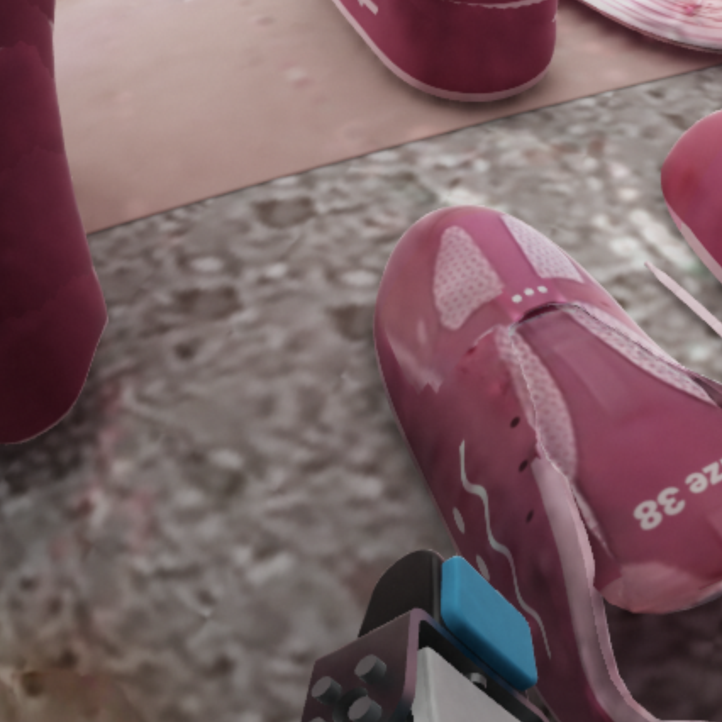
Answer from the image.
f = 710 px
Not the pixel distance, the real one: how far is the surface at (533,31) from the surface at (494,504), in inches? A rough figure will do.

12 in

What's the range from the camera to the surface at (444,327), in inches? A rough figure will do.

10 in

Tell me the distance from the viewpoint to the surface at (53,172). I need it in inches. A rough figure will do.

9 in

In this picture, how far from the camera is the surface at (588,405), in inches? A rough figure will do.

8 in

